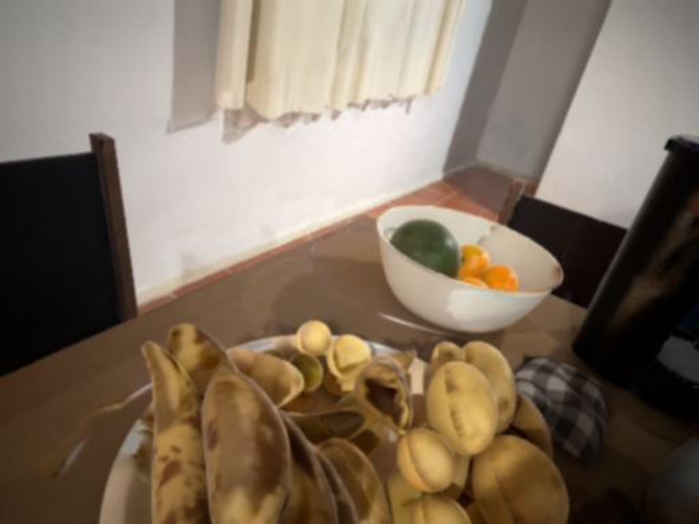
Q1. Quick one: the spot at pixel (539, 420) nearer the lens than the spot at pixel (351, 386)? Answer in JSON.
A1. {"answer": true}

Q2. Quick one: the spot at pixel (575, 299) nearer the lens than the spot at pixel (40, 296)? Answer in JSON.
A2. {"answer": false}

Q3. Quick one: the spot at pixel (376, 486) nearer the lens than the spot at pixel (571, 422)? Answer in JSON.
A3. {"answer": true}

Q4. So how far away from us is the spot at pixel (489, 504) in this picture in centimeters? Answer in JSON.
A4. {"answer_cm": 28.4}

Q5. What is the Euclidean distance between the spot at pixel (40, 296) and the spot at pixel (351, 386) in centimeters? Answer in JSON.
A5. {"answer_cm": 49.0}

